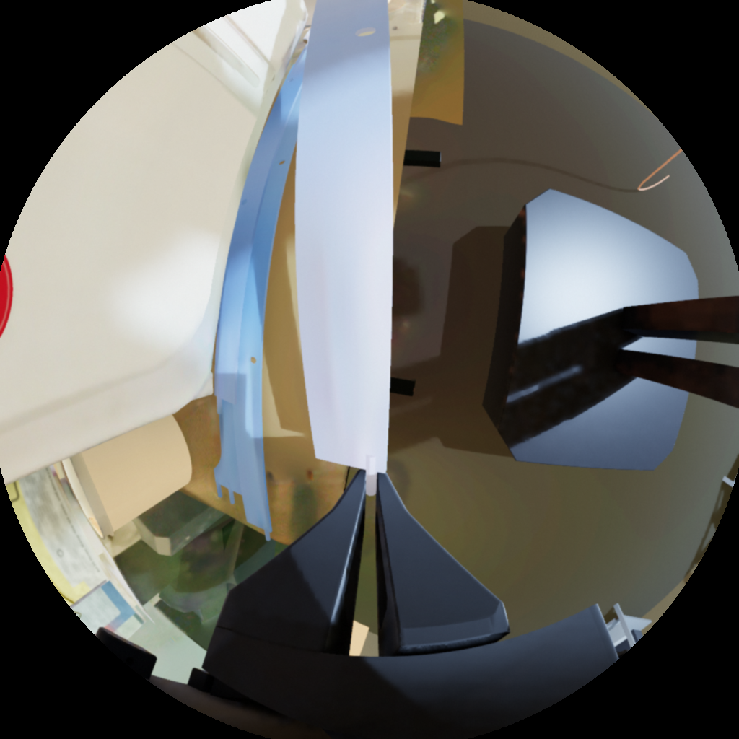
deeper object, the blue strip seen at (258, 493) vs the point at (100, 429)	blue strip seen at (258, 493)
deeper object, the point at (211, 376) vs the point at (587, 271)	point at (587, 271)
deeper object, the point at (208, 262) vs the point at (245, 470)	point at (245, 470)
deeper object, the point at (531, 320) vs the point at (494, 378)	point at (494, 378)
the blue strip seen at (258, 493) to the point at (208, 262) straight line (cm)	18.8
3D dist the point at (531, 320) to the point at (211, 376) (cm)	52.3
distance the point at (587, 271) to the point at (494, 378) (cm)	33.8
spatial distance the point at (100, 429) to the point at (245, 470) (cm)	13.0
